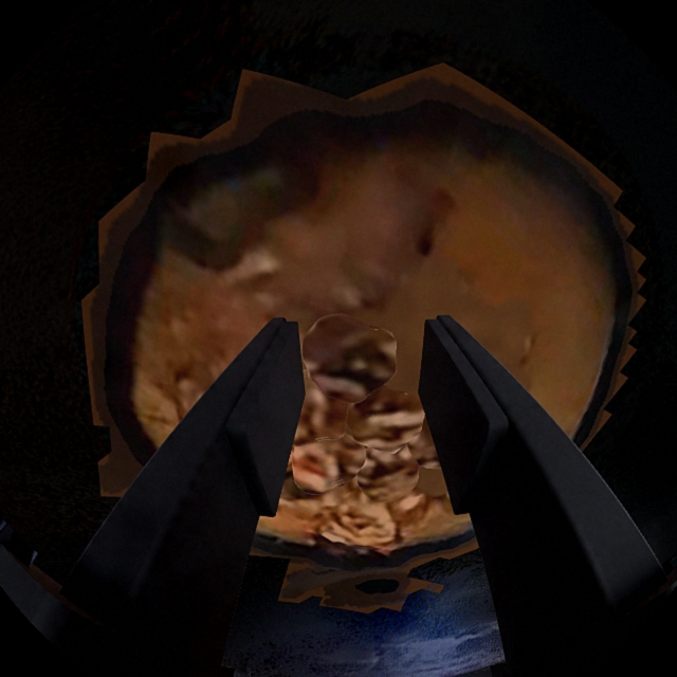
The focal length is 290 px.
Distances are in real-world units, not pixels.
range point (x=172, y=190) to point (x=286, y=614): 22.1 cm
point (x=400, y=163) distance to camera: 6.8 cm
point (x=172, y=190) camera range: 6.3 cm
camera proximity point (x=561, y=535) vs point (x=413, y=332): point (x=561, y=535)
point (x=23, y=397) to point (x=561, y=535) dist: 14.9 cm
viewer distance to point (x=286, y=614): 12.0 cm
depth reading for point (x=126, y=315): 7.7 cm
point (x=126, y=315) ↔ point (x=413, y=332) distance: 9.6 cm
